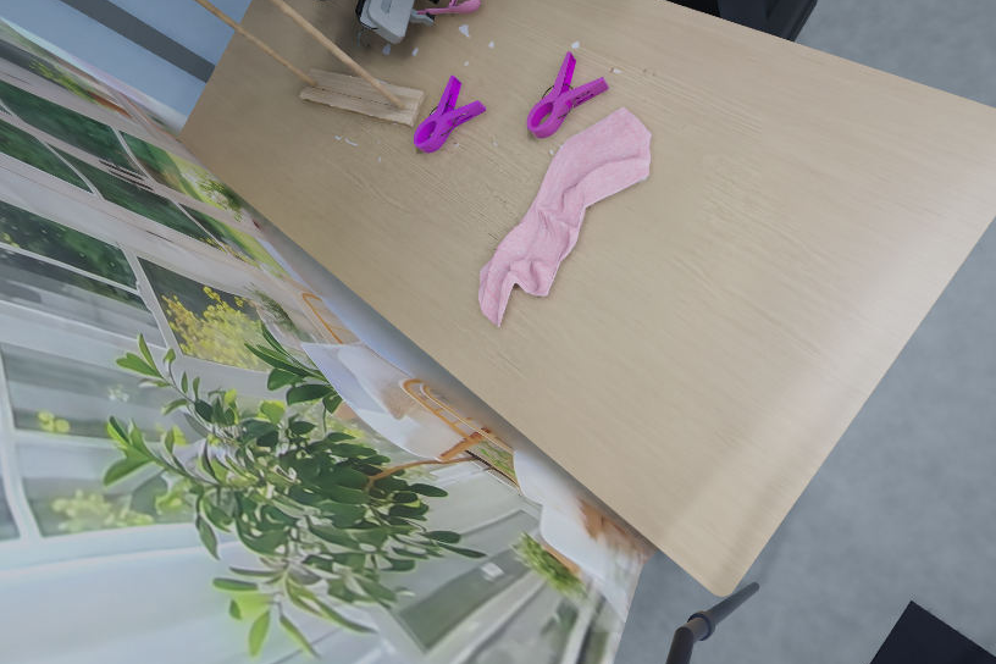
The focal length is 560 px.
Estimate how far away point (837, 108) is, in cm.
78.2
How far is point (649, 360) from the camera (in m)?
0.827
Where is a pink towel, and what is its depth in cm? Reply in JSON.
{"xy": [624, 158], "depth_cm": 89.7}
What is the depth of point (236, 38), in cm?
138.7
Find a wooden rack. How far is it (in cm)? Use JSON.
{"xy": [409, 103], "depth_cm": 109.4}
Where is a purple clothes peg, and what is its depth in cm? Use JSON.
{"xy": [562, 105], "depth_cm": 93.3}
